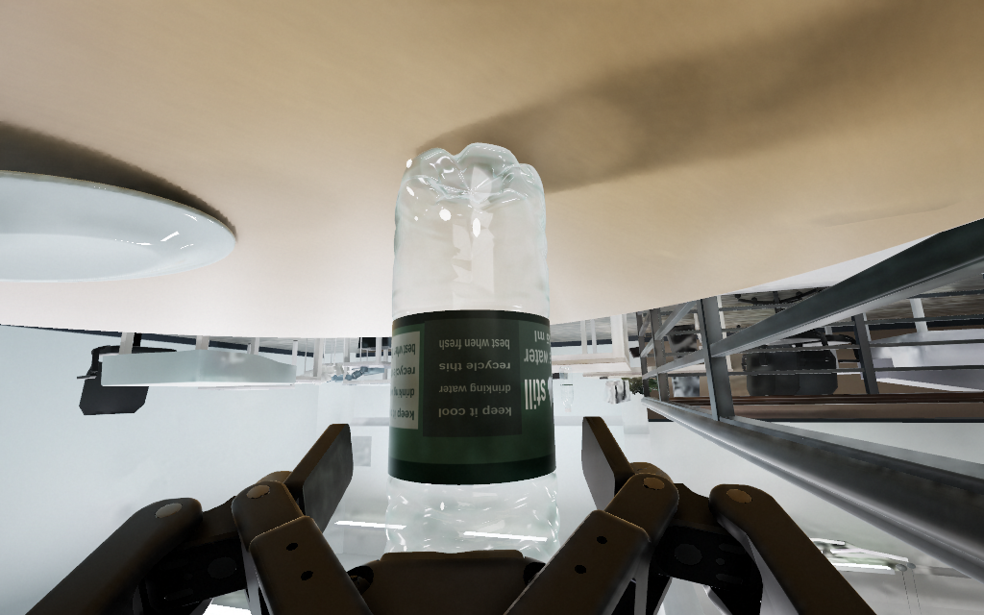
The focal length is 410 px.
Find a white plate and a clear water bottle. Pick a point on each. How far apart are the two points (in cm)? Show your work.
White plate: at (134, 244), depth ≈ 20.2 cm
Clear water bottle: at (466, 298), depth ≈ 13.6 cm
Difference in the image plane ≈ 16.9 cm
Depth difference = 20.2 − 13.6 = 6.6 cm
Straight-line distance = √(difference in the image plane² + depth difference²) = √(16.9² + 6.6²) = 18.1 cm
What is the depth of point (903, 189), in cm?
19.9
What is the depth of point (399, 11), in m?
0.101
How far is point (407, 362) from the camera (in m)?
0.140
